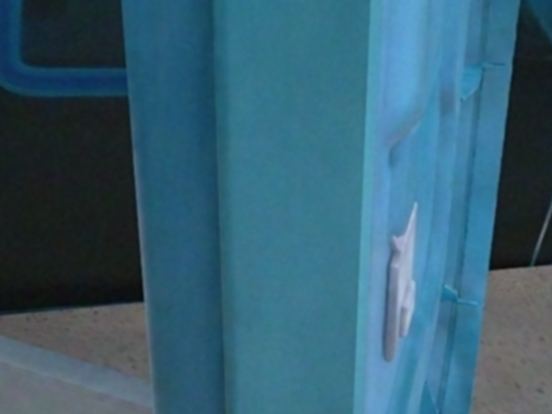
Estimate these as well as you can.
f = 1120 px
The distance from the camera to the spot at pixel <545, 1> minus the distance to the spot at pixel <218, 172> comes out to 61.2 centimeters.
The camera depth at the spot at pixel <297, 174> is 6.8 centimeters.
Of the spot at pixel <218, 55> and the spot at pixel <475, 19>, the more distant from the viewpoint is the spot at pixel <475, 19>.
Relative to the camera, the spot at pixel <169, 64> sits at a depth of 6.9 centimeters.
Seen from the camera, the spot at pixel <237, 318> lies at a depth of 7.5 centimeters.
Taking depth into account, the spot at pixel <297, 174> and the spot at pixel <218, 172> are 0.5 centimeters apart.
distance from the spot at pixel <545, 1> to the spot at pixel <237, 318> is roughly 64.4 centimeters
